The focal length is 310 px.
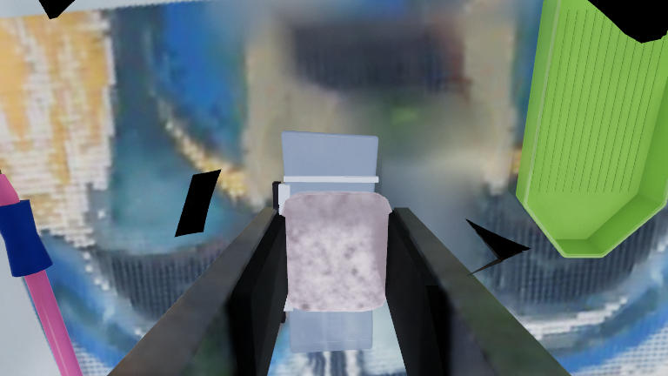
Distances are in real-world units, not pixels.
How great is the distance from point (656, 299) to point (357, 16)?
0.165 metres

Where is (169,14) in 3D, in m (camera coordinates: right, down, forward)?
(-0.055, -0.058, 0.103)

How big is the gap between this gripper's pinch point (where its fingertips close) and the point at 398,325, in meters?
0.028

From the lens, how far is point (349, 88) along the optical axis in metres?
0.109

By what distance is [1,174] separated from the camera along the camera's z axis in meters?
0.112

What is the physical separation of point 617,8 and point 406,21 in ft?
0.340

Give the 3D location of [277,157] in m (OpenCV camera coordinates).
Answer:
(-0.021, -0.011, 0.115)

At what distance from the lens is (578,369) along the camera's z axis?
0.137m

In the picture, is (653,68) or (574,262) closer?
(653,68)

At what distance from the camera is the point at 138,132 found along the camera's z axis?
113 mm

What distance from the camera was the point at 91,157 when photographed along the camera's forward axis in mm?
115

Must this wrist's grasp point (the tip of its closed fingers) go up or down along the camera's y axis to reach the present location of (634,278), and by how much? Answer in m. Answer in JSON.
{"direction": "down", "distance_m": 0.019}

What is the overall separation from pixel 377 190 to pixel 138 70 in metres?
0.094

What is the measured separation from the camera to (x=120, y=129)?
112 mm

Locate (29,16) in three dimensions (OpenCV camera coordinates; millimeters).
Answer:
(-102, -57, 103)

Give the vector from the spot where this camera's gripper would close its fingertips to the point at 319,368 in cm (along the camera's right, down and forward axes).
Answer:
(-0.7, 6.3, 4.8)

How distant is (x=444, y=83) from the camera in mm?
108

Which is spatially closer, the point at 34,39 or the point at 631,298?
the point at 34,39

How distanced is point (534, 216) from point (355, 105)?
7.4 cm

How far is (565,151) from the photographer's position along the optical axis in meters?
0.111

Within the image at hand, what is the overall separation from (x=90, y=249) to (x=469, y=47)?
162 millimetres

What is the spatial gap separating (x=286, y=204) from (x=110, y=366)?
0.128 meters

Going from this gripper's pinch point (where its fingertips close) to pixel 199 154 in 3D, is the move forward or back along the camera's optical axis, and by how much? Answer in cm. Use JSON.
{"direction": "forward", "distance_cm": 2.5}

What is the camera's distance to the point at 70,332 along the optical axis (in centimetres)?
13.4
